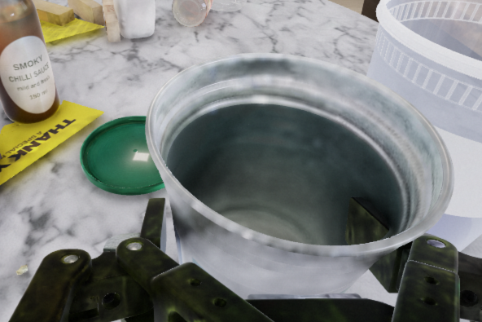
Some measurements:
> Which ways, and how much each, should the gripper shift so its fingertips land on the wooden block at <94, 8>? A rough figure will do.
0.14 metres to the left, 0.11 metres up and 0.34 metres forward to reach the wooden block at <94, 8>.
> need to line the fingers up with the yellow leaflet at <39, 140>, which way, left or right?
Confirmed: left.
> how far in front of the tool tip is the yellow leaflet at <39, 140>, along the approach
A rough figure will do.
0.14 metres.
